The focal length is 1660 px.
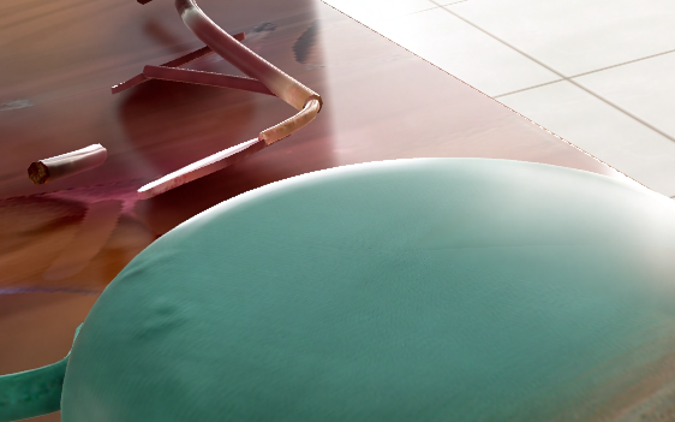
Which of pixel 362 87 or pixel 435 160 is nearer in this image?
pixel 435 160

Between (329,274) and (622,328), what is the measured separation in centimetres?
3.9

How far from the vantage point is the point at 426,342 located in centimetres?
19.5

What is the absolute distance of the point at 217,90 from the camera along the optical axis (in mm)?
405

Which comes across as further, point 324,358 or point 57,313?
point 57,313

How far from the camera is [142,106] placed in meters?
0.401

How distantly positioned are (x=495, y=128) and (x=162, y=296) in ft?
0.527

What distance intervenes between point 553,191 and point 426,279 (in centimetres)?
3.0

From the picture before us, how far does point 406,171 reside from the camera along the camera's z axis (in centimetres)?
24.0

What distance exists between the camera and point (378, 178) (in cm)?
23.8

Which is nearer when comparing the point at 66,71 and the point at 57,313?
the point at 57,313

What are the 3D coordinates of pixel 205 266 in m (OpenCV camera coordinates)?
(-0.017, 0.007, 0.219)

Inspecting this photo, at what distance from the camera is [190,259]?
22.2 centimetres

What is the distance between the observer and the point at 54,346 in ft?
0.961

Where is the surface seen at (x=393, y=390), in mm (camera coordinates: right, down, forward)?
(6, 20, 187)

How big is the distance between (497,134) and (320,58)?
74 millimetres

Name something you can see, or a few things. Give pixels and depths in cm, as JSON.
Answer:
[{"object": "pink sunglasses", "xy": [268, 81], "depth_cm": 36.6}]

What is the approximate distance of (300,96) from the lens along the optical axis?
35.7cm
